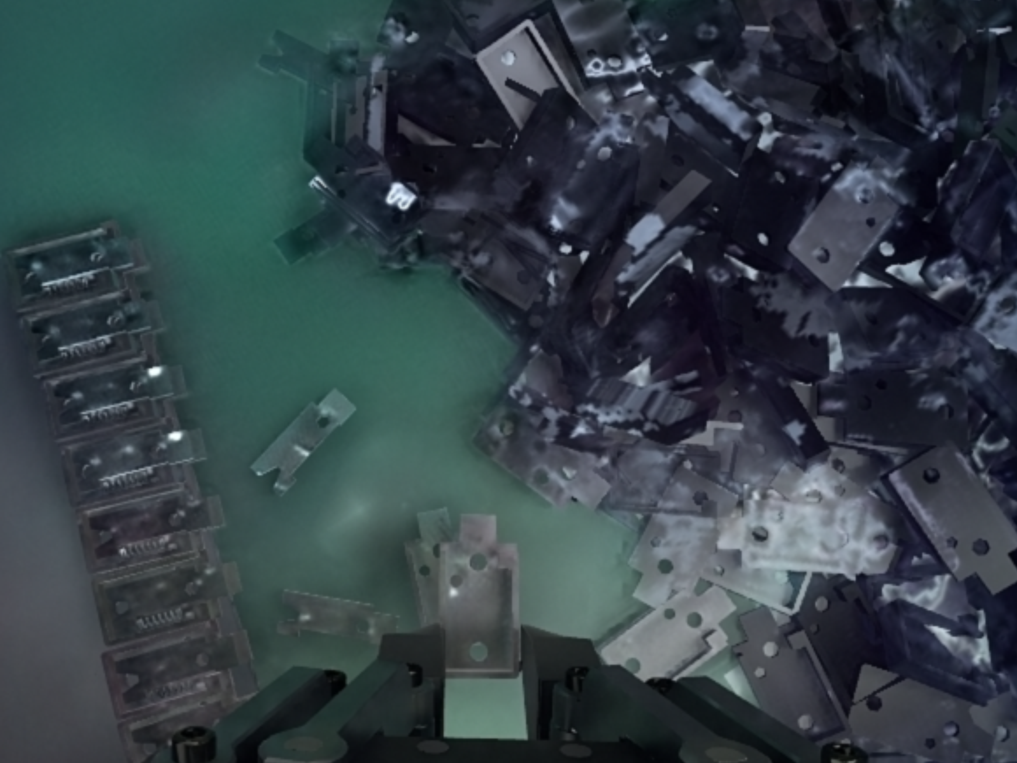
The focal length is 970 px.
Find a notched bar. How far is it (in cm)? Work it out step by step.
Position in the image: (293, 435)
Opposite edges: (278, 467), (345, 397)
Size in pixels = √((345 − 278)² + (467 − 397)²) = 97 px
True size ≈ 2.7 cm
Distance = focal length × true size ÷ size in pixels = 970 × 2.7 ÷ 97 = 27.0 cm
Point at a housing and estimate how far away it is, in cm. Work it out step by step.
Position in the image: (121, 460)
Opposite edges: (63, 475), (203, 442)
Size in pixels = √((203 − 63)² + (475 − 442)²) = 144 px
True size ≈ 3.8 cm
Distance = focal length × true size ÷ size in pixels = 970 × 3.8 ÷ 144 = 25.6 cm
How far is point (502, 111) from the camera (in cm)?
27.5
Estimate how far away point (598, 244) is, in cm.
26.4
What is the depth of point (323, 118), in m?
0.282
